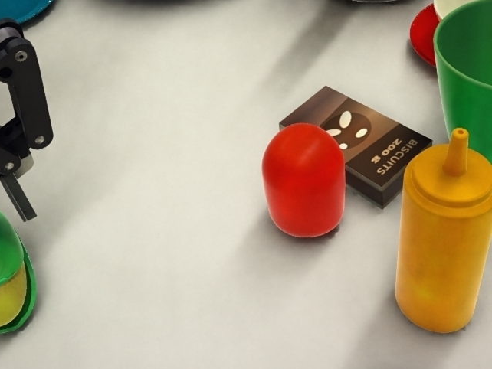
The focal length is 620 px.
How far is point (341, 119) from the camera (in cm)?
36.2
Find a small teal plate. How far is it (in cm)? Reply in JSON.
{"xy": [15, 4], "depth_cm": 57.3}
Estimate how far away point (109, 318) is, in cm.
31.5
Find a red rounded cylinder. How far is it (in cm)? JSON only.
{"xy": [309, 184], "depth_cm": 29.0}
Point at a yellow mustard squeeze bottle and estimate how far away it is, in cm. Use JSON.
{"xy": [460, 188], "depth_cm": 22.1}
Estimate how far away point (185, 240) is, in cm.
34.3
